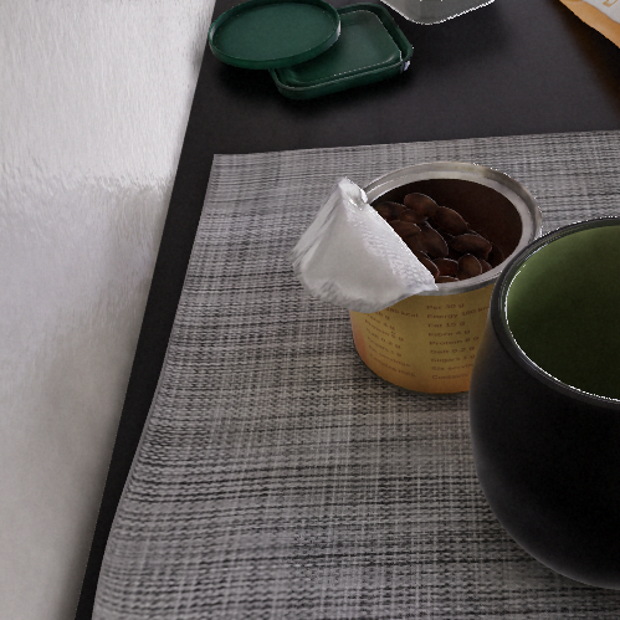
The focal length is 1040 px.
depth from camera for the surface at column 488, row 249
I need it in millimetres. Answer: Approx. 454 millimetres.
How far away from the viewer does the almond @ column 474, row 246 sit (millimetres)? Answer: Approx. 454 millimetres.
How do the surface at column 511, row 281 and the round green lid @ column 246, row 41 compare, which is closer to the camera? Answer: The surface at column 511, row 281.
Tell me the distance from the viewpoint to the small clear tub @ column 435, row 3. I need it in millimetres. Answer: Approx. 667 millimetres.
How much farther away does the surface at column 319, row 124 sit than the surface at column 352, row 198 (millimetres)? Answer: Approx. 176 millimetres.
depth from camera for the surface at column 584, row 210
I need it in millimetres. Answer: Approx. 525 millimetres.
